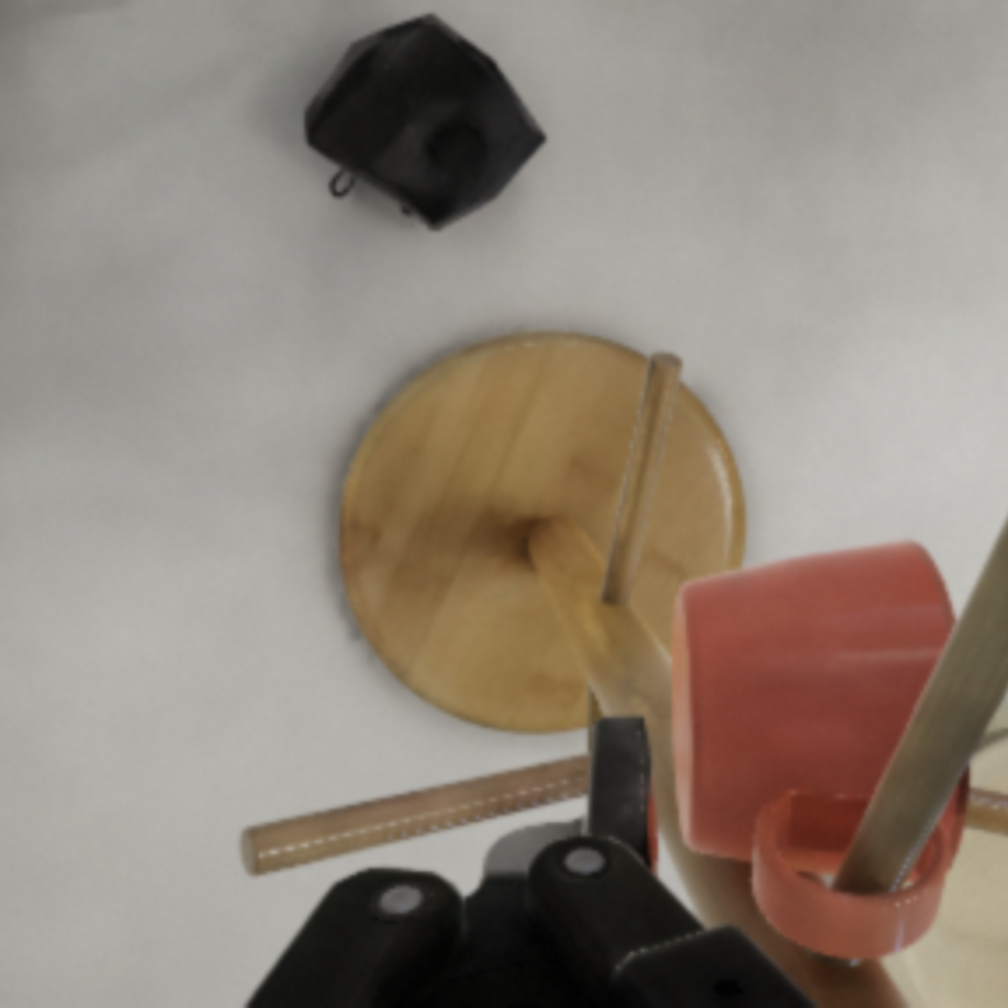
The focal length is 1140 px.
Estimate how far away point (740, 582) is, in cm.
18.8
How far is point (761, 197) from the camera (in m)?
0.45
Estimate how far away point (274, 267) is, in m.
0.42
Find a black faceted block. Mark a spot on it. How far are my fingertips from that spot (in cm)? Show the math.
Where the fingertips would meet: pixel (837, 759), depth: about 16.9 cm
Black faceted block: pixel (456, 131), depth: about 38.0 cm
Forward = object depth - fingertip depth = 38.0 - 16.9 = 21.1 cm
Right of the fingertips: about -8.6 cm
Down from the fingertips: about -16.2 cm
Total distance = sqrt(forward^2 + right^2 + down^2) = sqrt(21.1^2 + (-8.6)^2 + (-16.2)^2) = 28.0 cm
